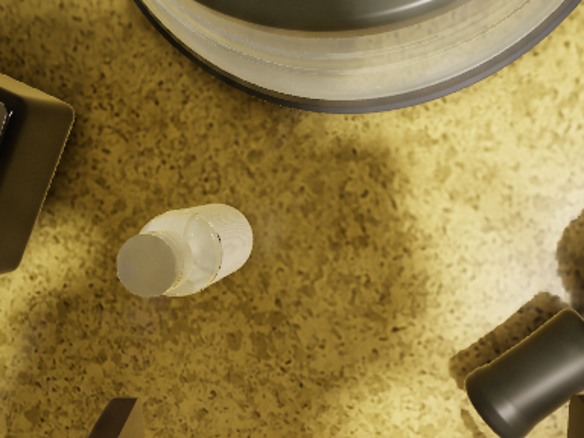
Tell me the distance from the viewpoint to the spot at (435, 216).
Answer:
Approximately 33.9 cm.
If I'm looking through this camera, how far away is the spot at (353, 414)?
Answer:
The camera is 35.4 cm from the spot at (353, 414).
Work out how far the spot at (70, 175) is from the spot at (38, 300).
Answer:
That's roughly 6.8 cm.
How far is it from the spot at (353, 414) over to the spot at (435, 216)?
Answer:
Looks like 10.5 cm.
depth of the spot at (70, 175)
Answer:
Approximately 37.2 cm.
